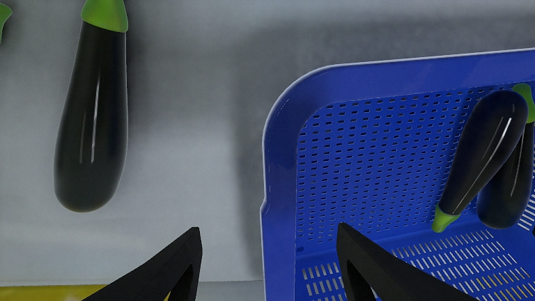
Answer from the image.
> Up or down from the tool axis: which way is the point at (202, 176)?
Down
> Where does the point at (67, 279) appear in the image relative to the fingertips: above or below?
Below
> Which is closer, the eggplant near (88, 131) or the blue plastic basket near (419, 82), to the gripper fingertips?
The blue plastic basket
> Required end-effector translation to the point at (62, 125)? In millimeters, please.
Left: 133 mm, then up: 24 mm, then forward: 78 mm
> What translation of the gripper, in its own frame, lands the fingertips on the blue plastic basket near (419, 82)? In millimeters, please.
Right: 73 mm, then up: 57 mm, then forward: 41 mm
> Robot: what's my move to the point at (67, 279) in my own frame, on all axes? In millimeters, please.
Left: 200 mm, then down: 147 mm, then forward: 105 mm
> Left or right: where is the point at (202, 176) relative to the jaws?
Left
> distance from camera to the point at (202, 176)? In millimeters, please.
250 mm
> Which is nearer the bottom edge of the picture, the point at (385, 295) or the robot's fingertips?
The point at (385, 295)
